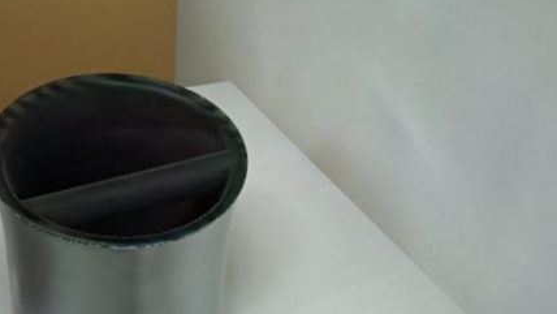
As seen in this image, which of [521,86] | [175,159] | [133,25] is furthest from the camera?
[133,25]

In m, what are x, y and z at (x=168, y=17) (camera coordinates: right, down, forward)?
(-0.137, -0.174, 1.405)

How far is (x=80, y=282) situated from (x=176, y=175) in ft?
0.335

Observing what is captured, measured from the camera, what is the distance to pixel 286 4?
3.714 ft

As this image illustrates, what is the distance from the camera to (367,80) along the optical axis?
1.013m

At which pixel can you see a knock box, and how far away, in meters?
(125, 193), 0.782 meters

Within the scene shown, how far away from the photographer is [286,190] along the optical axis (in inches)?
42.75

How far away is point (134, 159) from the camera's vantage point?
0.889 meters

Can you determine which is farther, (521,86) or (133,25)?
(133,25)

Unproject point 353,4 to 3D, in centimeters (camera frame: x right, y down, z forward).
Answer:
(6.7, -13.7, 101.4)

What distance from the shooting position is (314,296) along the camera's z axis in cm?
93.9

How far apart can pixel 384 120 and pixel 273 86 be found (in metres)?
0.220

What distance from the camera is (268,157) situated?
3.747ft

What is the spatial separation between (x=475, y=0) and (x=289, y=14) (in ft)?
1.028

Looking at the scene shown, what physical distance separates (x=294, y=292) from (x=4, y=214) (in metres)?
0.276

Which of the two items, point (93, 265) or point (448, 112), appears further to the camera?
point (448, 112)

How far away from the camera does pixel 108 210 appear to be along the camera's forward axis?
0.777 m

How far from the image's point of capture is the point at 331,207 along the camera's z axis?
106.4 centimetres
